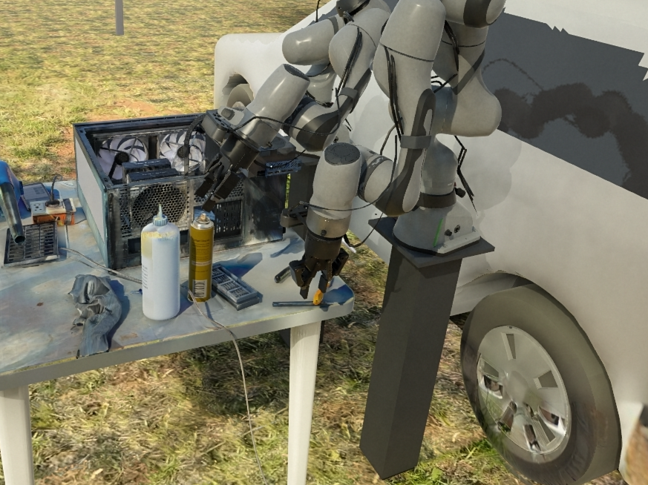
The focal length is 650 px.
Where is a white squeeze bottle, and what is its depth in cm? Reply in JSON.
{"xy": [154, 289], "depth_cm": 138.7}
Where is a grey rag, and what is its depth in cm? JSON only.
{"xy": [87, 291], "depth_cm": 146.8}
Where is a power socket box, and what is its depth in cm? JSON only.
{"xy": [38, 209], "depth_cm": 176.5}
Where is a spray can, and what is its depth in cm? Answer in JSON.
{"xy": [196, 279], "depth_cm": 147.4}
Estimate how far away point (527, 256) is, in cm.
183.0
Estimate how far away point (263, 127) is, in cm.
135.9
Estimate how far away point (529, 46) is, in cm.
188.7
